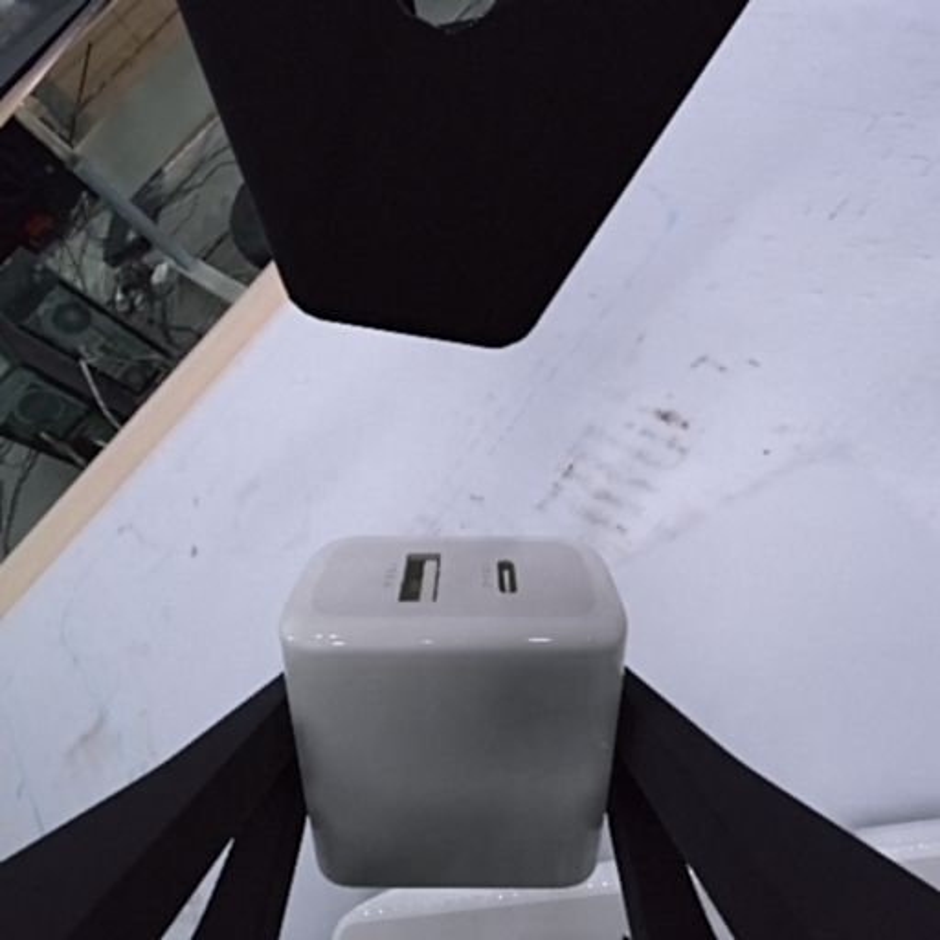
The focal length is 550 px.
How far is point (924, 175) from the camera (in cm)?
24.6
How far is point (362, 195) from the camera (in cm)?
2.9
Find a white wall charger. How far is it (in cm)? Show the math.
Location: (505, 783)
Endpoints: (453, 536), (453, 888)
Size in pixels = 888 − 536 = 352 px
Real size ≈ 5.3 cm
Distance from the camera = focal length × real size ÷ size in pixels = 550 × 5.3 ÷ 352 = 8.3 cm
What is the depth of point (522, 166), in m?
0.03
